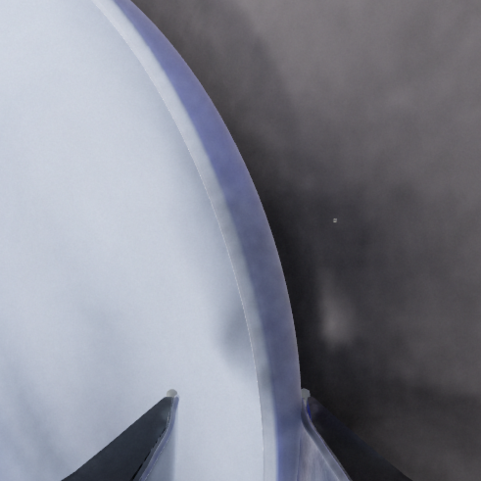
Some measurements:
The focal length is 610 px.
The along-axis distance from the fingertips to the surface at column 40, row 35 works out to 69mm.
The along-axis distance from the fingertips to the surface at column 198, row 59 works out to 31mm.
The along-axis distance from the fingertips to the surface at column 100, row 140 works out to 54mm.
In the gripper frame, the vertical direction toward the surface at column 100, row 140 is up.
